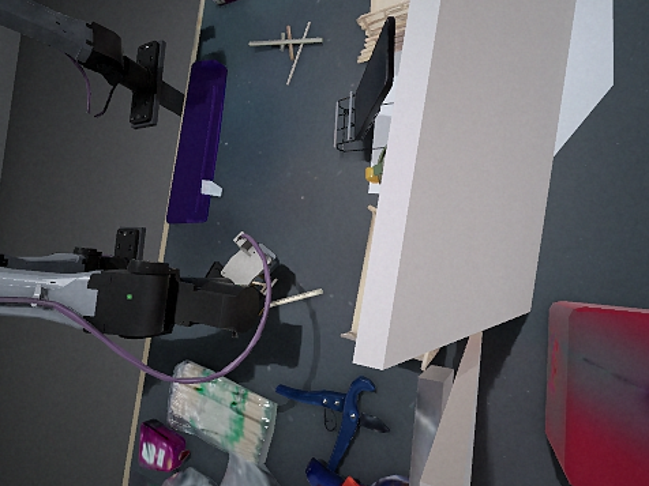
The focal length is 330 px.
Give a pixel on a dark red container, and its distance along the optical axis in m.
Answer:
[634,419], 0.311 m

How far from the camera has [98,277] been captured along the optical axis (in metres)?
0.332

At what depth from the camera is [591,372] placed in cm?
32.5

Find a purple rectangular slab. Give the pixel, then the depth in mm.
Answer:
(202, 109), 706 mm

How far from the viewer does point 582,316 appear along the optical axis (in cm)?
33.4

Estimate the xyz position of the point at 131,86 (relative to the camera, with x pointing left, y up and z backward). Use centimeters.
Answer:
(45.4, 36.6, -73.6)

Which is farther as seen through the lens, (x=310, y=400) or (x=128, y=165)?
(x=128, y=165)

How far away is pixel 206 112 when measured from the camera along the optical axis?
2.300ft

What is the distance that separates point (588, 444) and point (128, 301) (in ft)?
1.518

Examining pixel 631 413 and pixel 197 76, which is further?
pixel 197 76

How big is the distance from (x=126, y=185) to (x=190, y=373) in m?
1.706

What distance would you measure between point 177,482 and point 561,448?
0.629 meters

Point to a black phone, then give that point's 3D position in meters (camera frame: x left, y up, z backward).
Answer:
(378, 82), at (-0.058, 0.184, -0.386)

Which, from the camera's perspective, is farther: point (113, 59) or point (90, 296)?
point (113, 59)

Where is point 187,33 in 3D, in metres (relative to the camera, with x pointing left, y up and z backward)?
(0.792, 1.197, -1.827)

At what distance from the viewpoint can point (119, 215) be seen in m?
1.917

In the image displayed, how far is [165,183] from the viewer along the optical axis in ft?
5.852

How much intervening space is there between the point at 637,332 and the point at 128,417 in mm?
2141

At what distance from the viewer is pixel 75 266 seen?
1.892 feet

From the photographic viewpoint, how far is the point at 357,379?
508mm
